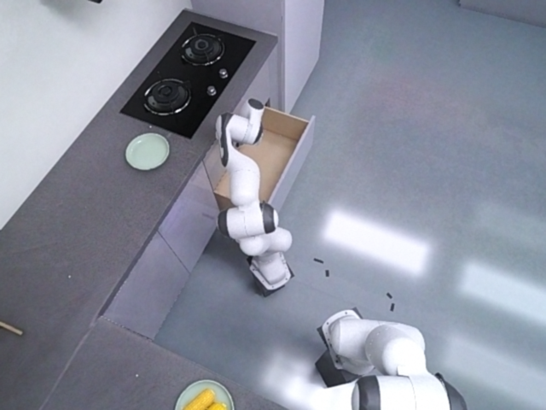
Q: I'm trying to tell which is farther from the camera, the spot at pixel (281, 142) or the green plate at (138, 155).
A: The spot at pixel (281, 142).
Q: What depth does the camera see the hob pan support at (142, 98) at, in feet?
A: Approximately 6 ft.
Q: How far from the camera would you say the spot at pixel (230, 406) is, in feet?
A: Approximately 4 ft.
